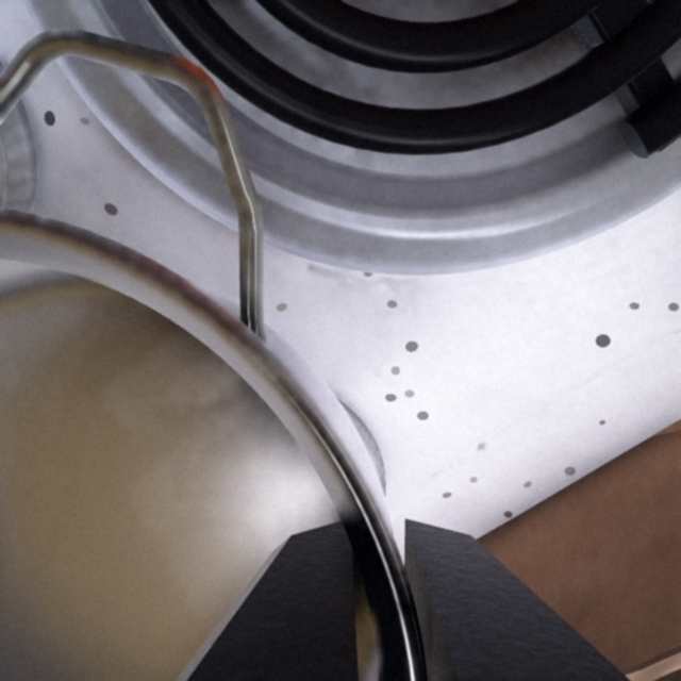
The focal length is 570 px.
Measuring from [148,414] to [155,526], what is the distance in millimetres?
16

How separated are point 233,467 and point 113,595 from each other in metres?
0.03

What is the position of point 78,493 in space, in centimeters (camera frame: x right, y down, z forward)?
(-3.9, 2.3, 8.5)

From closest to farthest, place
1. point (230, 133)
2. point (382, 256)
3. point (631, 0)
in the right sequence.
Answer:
1. point (230, 133)
2. point (631, 0)
3. point (382, 256)

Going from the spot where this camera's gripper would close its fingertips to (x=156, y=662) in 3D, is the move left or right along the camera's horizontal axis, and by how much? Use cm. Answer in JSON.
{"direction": "left", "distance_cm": 3.2}

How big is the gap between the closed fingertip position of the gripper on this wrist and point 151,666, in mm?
39

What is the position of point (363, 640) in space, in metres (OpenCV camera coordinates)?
(0.003, 0.041, 0.079)

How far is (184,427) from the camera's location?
81 millimetres

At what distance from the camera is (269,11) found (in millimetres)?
76

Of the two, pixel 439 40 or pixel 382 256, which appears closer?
pixel 439 40

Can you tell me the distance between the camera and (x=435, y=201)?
9.4cm

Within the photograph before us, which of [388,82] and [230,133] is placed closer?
[230,133]

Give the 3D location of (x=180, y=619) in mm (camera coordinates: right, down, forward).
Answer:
(-23, 41, 84)

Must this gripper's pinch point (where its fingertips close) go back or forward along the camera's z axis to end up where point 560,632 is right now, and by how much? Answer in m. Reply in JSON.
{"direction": "back", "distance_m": 0.027}

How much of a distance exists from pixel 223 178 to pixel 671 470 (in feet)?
0.33

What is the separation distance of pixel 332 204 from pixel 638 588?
0.09m

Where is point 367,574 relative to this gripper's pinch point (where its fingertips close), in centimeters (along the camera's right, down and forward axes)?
(-0.2, -1.2, -1.8)

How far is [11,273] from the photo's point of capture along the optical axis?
0.08 metres

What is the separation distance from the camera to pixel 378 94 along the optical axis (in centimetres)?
9.2

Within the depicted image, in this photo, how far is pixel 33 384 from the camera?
0.276 feet

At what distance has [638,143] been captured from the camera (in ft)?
0.27

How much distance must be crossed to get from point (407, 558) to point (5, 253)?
0.178 feet

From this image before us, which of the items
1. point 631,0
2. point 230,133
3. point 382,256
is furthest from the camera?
point 382,256

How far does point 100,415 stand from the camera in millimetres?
83

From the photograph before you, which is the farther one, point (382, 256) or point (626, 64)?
point (382, 256)

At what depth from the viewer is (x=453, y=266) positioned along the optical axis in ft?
0.33

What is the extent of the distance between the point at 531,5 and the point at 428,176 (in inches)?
1.14
